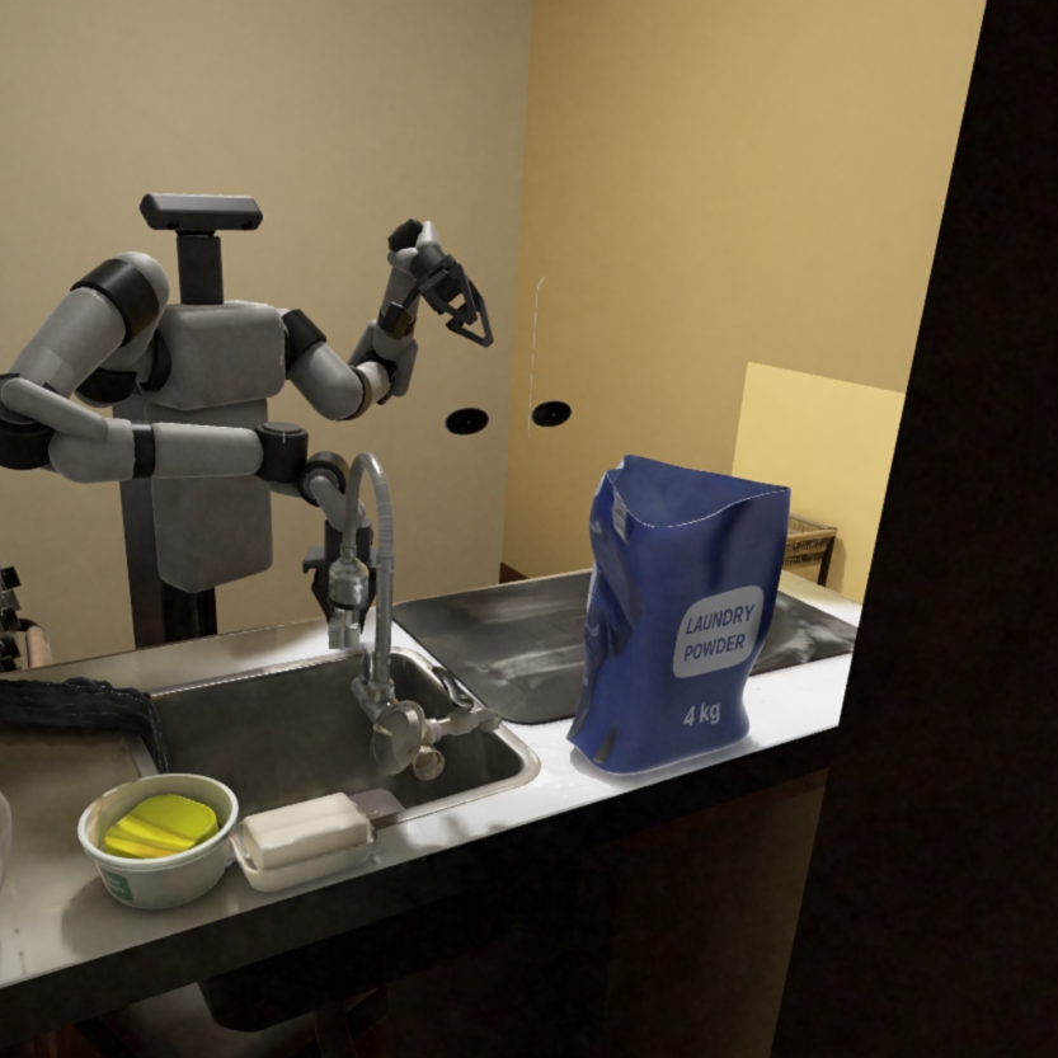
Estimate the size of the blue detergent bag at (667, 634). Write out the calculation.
True size ≈ 32.1 cm
Edges: (642, 772), (699, 469)
Size in the image = √((699 − 642)² + (772 − 469)²) = 308 px
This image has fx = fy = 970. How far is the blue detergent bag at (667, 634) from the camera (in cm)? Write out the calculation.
Depth = focal length × true size / size in the image = 970 × 32.1 / 308 = 101.1 cm
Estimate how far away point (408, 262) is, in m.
1.406
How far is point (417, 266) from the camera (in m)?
1.394
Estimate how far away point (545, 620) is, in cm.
137.1
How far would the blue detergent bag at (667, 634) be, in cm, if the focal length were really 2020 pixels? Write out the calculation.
Depth = focal length × true size / size in the image = 2020 × 32.1 / 308 = 210.5 cm
